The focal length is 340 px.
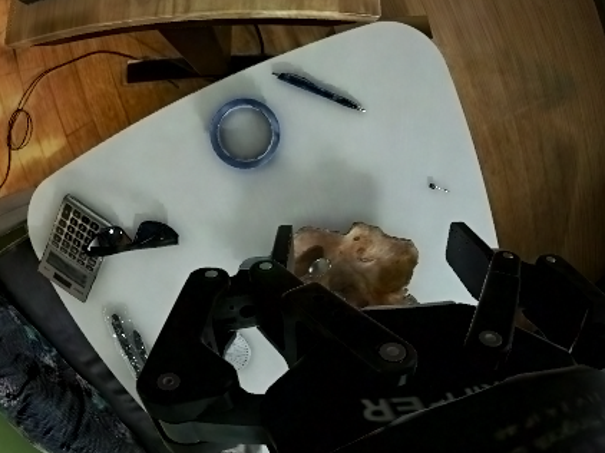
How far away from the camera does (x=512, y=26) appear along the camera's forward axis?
1132 mm

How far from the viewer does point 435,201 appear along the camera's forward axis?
1.677 ft

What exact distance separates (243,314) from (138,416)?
1009mm

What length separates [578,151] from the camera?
1.349 meters

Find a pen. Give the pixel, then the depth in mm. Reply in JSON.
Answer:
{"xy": [301, 83], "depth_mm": 428}

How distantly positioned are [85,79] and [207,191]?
1011 mm

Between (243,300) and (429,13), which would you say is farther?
(429,13)

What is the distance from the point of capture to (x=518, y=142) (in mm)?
1286

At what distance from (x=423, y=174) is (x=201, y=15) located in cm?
40.9

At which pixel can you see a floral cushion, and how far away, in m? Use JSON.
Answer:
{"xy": [89, 417], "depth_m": 0.731}

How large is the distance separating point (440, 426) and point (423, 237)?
1.716 feet

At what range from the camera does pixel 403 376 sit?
0.214 feet

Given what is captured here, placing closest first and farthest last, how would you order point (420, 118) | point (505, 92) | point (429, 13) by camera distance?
point (420, 118) < point (429, 13) < point (505, 92)

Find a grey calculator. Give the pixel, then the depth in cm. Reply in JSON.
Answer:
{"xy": [82, 225], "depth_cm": 43.8}

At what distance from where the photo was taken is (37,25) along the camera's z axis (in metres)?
0.337

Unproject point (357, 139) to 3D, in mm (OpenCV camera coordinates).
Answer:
(80, -125, 470)

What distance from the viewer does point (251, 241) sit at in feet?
1.614

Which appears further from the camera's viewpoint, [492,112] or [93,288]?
[492,112]

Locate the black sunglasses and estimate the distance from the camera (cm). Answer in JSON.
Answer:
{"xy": [161, 234], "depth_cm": 46.7}

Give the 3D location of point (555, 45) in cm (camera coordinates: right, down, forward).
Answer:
(128.3, -88.5, 117.6)

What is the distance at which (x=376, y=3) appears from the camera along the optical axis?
40.5 centimetres
